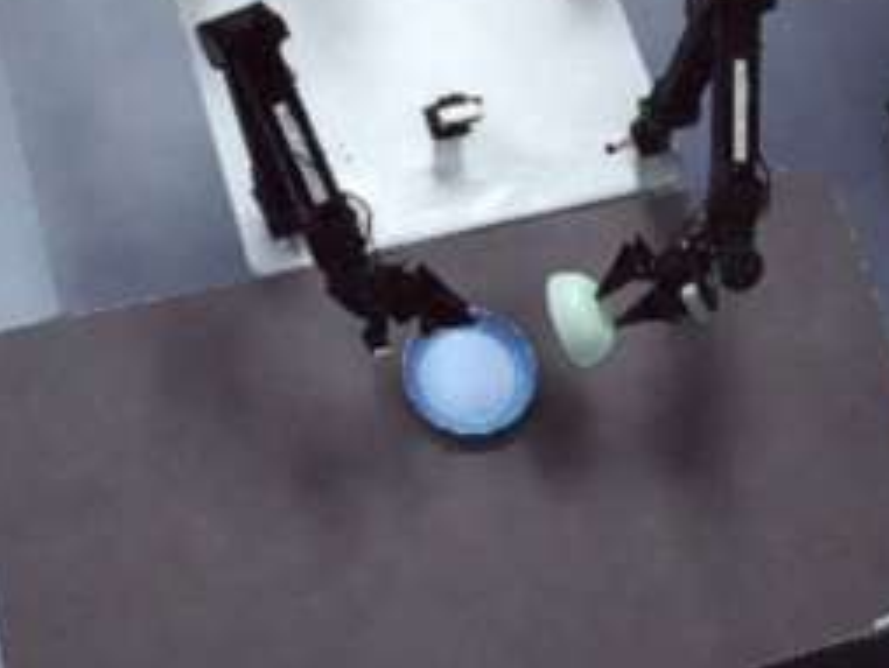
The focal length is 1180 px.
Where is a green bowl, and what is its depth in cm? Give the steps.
Position in the image: (568, 292)
Edges: (561, 273), (601, 354)
Size in pixels = √((601 − 561)² + (354 − 273)²) = 90 px
Actual size ≈ 12.4 cm
Distance from the camera = focal length × actual size ÷ size in pixels = 1180 × 12.4 ÷ 90 = 162.6 cm
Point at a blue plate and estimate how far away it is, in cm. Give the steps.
Position in the image: (442, 389)
Edges: (402, 370), (534, 370)
Size in pixels = 534 − 402 = 132 px
Actual size ≈ 19.6 cm
Distance from the camera = focal length × actual size ÷ size in pixels = 1180 × 19.6 ÷ 132 = 175.2 cm
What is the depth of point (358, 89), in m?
1.87
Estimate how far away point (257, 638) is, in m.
1.61
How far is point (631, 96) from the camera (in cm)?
194.5
